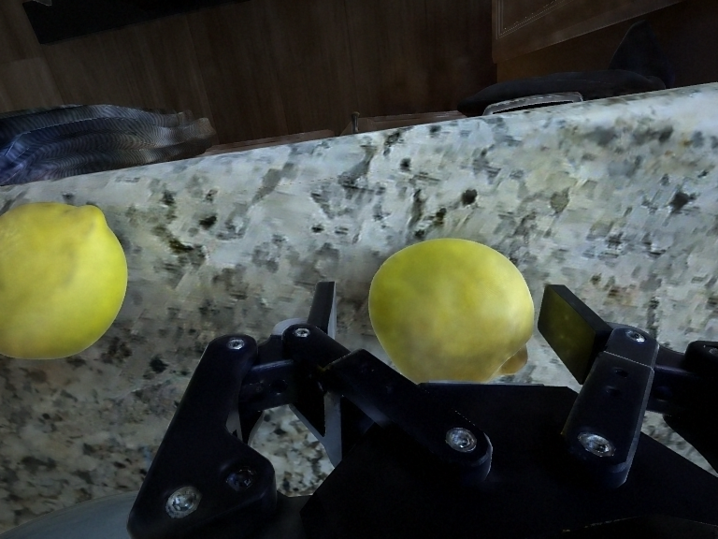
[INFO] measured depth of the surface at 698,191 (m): 0.169
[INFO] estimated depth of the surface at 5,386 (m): 0.217
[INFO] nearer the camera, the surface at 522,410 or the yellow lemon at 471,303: surface at 522,410
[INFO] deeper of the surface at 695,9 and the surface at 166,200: surface at 695,9
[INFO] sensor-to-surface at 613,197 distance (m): 0.171
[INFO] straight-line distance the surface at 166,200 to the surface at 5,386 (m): 0.155
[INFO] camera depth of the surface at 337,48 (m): 0.947
